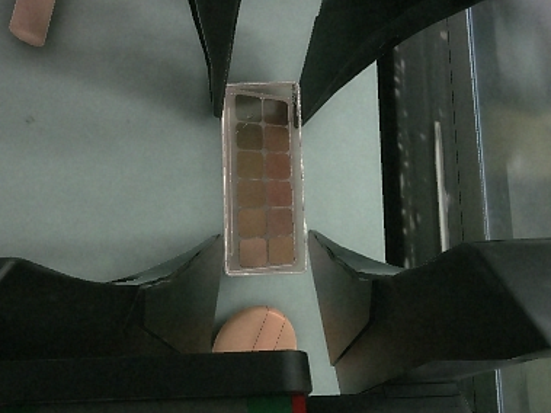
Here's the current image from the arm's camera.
By what amount is the pink tube at pixel (37, 3) deeper than pixel (300, 375)?
A: 3 centimeters
B: 10 centimeters
C: 1 centimeter
D: 5 centimeters
B: 10 centimeters

Can you estimate how far the pink tube at pixel (37, 3) is from the brown eyeshadow palette at pixel (271, 127)?
A: 14 centimeters
B: 21 centimeters
A: 14 centimeters

Range to pixel (105, 211)?
A: 2 centimeters
B: 3 centimeters
C: 7 centimeters
D: 13 centimeters
D: 13 centimeters

